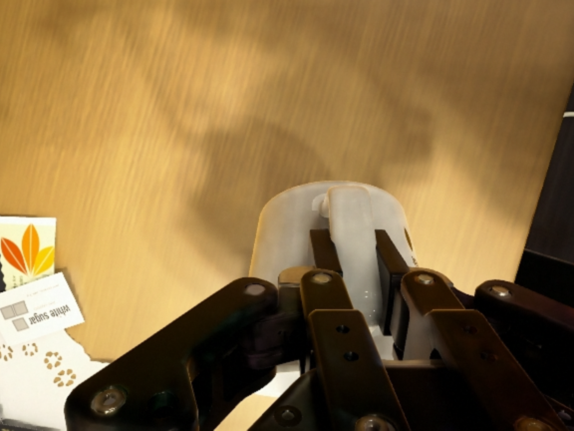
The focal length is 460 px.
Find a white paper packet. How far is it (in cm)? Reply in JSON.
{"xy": [31, 314], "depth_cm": 30.0}
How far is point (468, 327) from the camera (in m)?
0.098
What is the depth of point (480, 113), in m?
0.293
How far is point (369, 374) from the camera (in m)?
0.083
